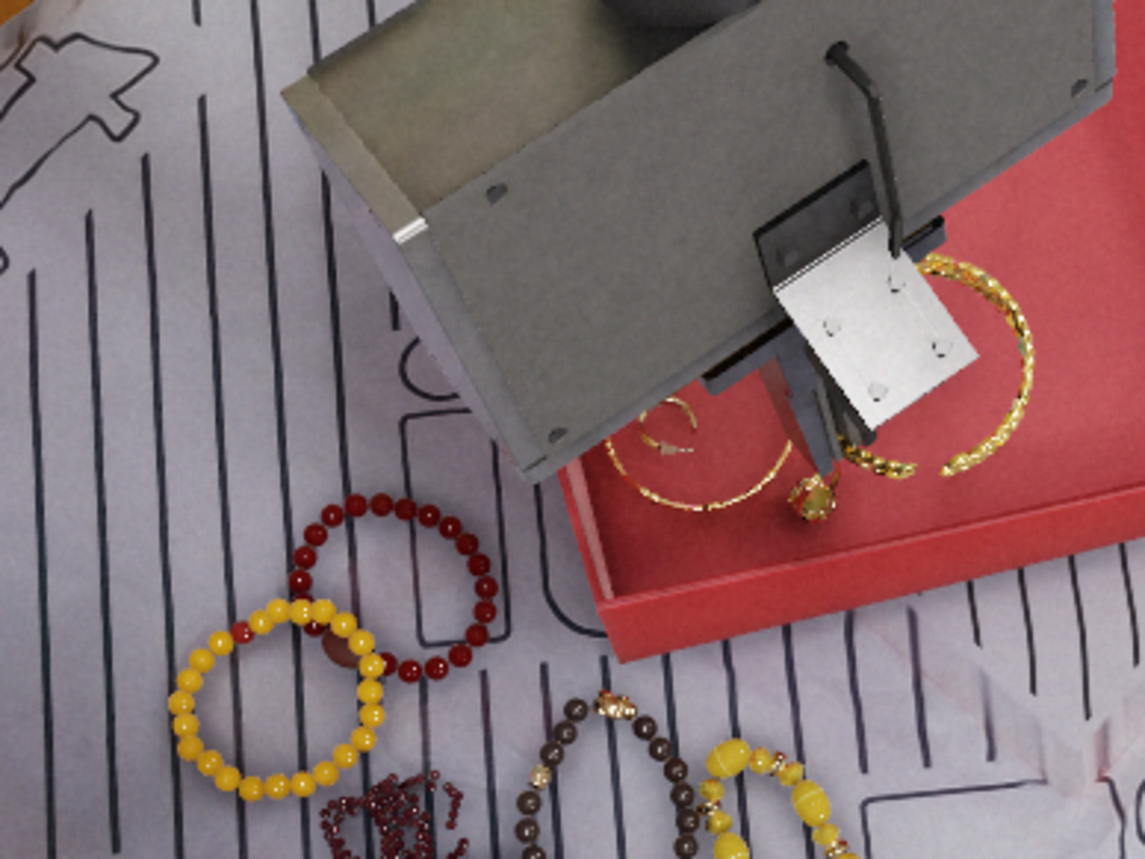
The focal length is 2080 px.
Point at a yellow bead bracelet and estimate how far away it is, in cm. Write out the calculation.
Location: (210, 768)
Opposite edges: (206, 776), (356, 625)
Size in pixels = √((356 - 206)² + (776 - 625)²) = 213 px
Real size ≈ 6.3 cm
Depth = focal length × real size / size in pixels = 2080 × 6.3 / 213 = 61.5 cm
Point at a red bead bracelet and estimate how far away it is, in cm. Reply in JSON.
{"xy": [435, 668], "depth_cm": 63.5}
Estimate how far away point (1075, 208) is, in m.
0.682
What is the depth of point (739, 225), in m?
0.400
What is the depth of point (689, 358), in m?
0.422
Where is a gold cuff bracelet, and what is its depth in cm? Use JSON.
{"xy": [1013, 317], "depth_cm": 51.9}
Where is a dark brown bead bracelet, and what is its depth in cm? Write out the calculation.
Location: (606, 701)
Opposite edges: (528, 772), (694, 855)
Size in pixels = √((694 - 528)² + (855 - 772)²) = 186 px
Real size ≈ 5.5 cm
Depth = focal length × real size / size in pixels = 2080 × 5.5 / 186 = 61.5 cm
